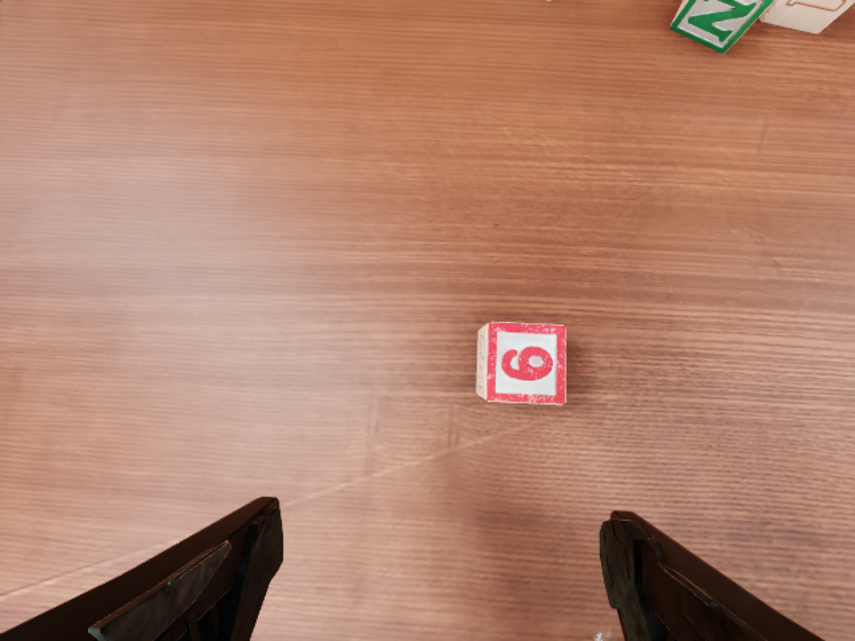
Tell me the width of the cube at (527, 371) in the real world. (Unit: centimeters) A rough figure will do.
about 4 centimeters

